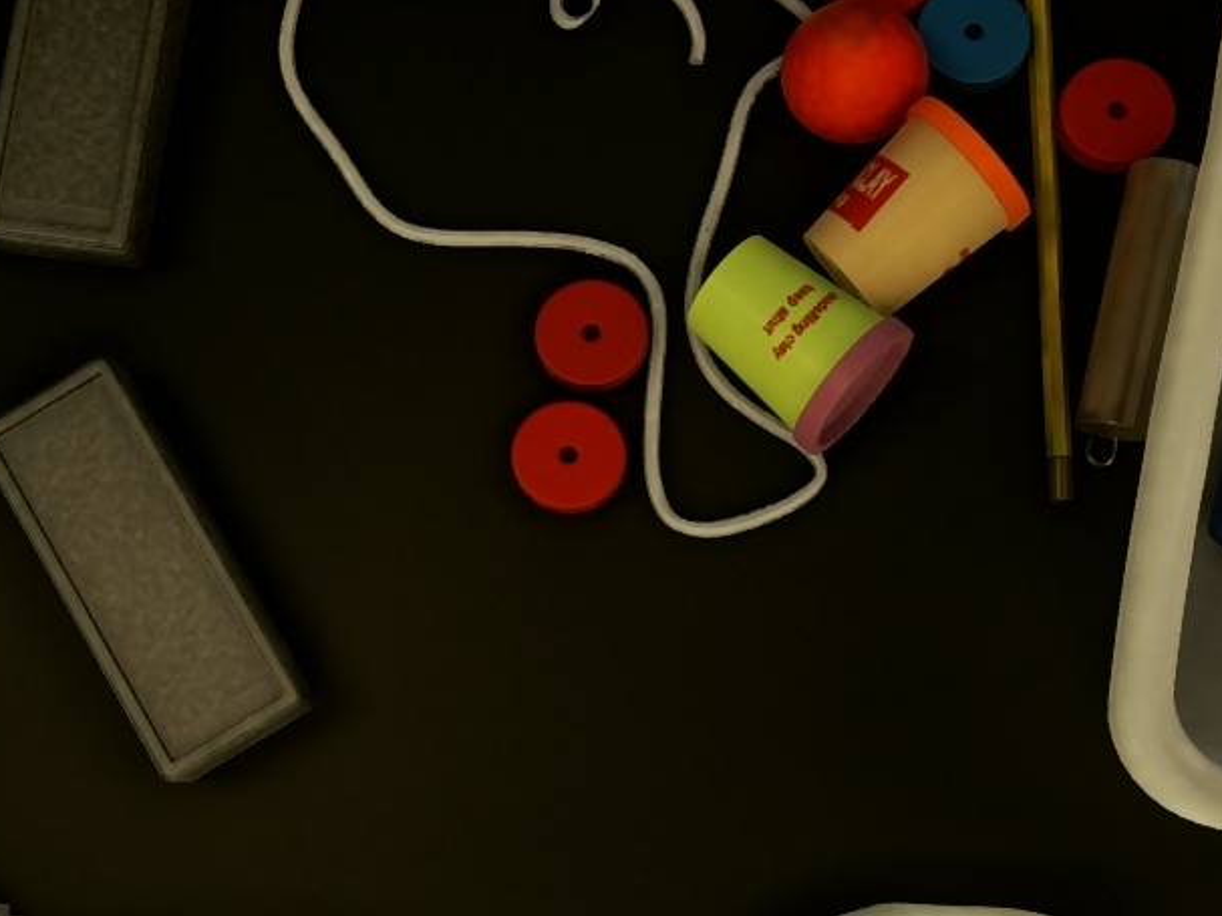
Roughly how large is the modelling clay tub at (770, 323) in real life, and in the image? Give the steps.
Actual span ~ 4.8 cm
Edge pixels: (712, 270), (832, 368)
Span in pixels = sqrt((832 - 712)**2 + (368 - 270)**2) = 155 px
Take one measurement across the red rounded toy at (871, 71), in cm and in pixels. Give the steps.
Actual span ~ 4.4 cm
Edge pixels: (781, 71), (927, 71)
Span in pixels = 927 - 781 = 146 px
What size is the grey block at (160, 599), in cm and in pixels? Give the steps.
Actual span ~ 12.8 cm
Edge pixels: (40, 390), (246, 748)
Span in pixels = sqrt((246 - 40)**2 + (748 - 390)**2) = 413 px
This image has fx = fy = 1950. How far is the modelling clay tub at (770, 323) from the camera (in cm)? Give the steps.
Distance = focal length * actual span / span in pixels = 1950 * 4.8 / 155 = 60.4 cm
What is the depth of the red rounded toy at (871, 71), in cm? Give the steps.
Distance = focal length * actual span / span in pixels = 1950 * 4.4 / 146 = 58.8 cm
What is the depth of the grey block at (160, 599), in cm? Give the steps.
Distance = focal length * actual span / span in pixels = 1950 * 12.8 / 413 = 60.4 cm
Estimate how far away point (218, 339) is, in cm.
63.0
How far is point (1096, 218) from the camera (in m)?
0.61
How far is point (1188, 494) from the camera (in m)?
0.50
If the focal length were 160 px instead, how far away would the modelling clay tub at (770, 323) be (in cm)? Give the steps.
Distance = focal length * actual span / span in pixels = 160 * 4.8 / 155 = 5.0 cm
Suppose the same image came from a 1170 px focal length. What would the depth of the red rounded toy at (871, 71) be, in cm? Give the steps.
Distance = focal length * actual span / span in pixels = 1170 * 4.4 / 146 = 35.3 cm
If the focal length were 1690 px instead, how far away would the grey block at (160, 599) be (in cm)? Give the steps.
Distance = focal length * actual span / span in pixels = 1690 * 12.8 / 413 = 52.4 cm
